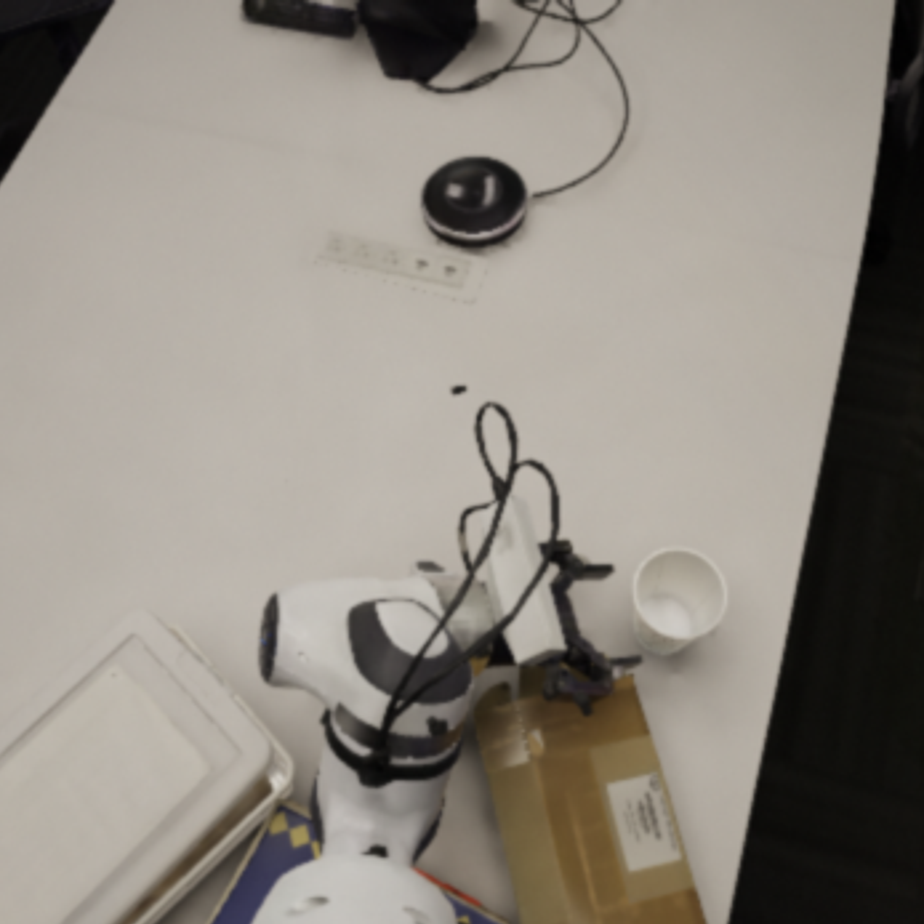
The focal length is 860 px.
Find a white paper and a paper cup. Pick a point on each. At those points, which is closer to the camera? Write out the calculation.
White paper: at (102, 762), depth: about 74.3 cm
Paper cup: at (693, 600), depth: about 87.6 cm
Compare the depths: 74.3 < 87.6
Closer: white paper
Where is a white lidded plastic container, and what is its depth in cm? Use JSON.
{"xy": [283, 773], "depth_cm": 85.5}
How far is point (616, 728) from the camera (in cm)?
81.4
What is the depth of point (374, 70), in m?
1.245
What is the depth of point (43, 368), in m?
1.058
